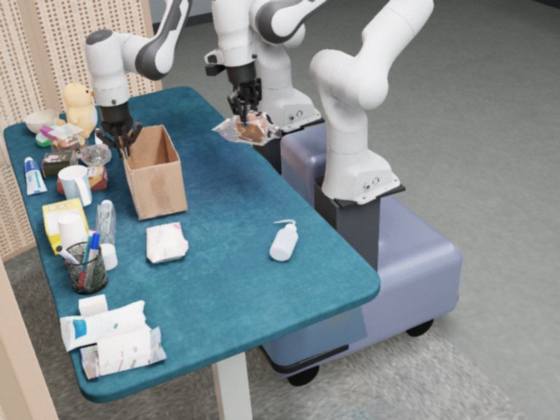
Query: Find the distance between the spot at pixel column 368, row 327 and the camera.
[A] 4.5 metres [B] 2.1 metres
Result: [B] 2.1 metres
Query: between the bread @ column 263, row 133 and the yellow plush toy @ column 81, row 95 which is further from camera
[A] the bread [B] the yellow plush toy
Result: [B] the yellow plush toy
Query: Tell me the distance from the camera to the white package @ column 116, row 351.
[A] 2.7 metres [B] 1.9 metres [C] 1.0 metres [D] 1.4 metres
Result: [D] 1.4 metres
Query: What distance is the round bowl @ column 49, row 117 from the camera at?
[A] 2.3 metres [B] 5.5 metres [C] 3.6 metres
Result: [A] 2.3 metres
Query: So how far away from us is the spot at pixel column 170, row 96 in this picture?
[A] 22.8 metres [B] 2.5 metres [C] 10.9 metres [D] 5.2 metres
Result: [B] 2.5 metres
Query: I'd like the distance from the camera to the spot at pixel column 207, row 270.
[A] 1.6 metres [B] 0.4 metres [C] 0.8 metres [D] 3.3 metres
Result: [A] 1.6 metres
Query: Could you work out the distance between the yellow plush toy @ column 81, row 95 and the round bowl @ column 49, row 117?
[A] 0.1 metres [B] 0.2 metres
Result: [B] 0.2 metres
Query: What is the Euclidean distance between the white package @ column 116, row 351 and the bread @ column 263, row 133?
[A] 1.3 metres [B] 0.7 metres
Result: [B] 0.7 metres
